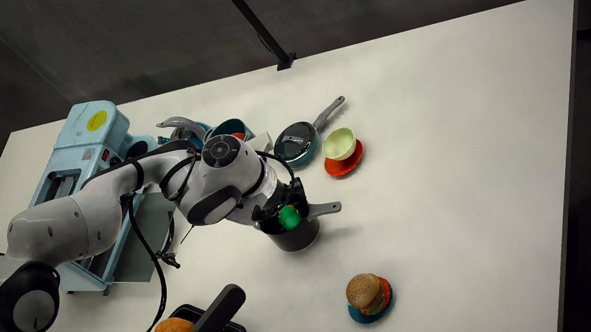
Check: the spot at (539, 136) nearer than 0.77 m to camera?
No.

The pale green bowl at (336, 145) or the spot at (208, 17): which one is farther away from the camera?
I'd go with the spot at (208, 17).

Distance, the pale green bowl at (336, 145) to the spot at (208, 17)?
Just about 1.06 m.

what is distance of the lid at (295, 147) to the camera
I'd say 2.08 m.

